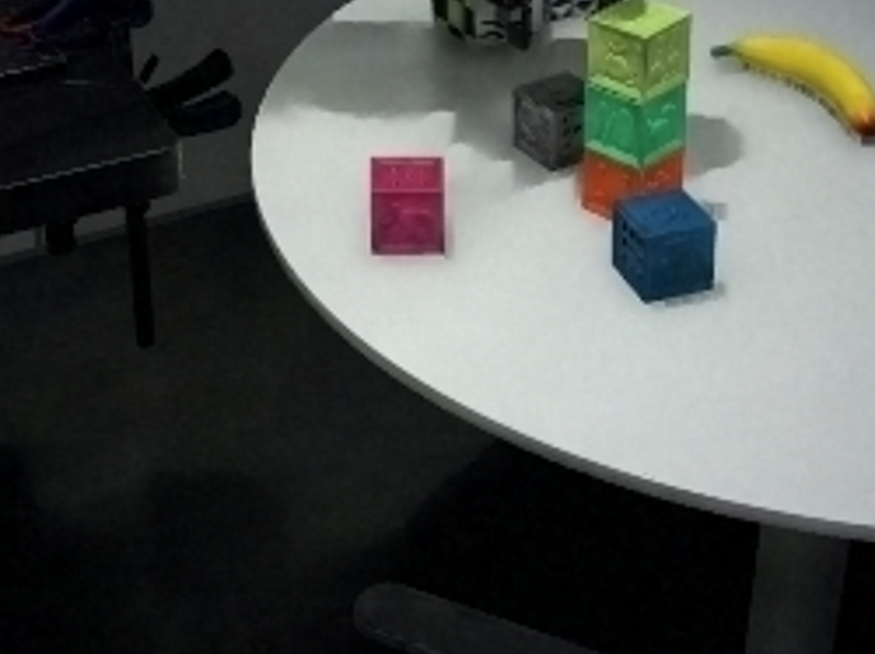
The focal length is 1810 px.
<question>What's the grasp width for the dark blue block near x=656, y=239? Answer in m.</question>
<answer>0.07 m</answer>
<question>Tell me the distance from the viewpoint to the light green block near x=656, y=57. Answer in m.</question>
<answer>1.28 m</answer>
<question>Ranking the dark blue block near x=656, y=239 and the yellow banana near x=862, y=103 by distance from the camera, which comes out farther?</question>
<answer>the yellow banana</answer>
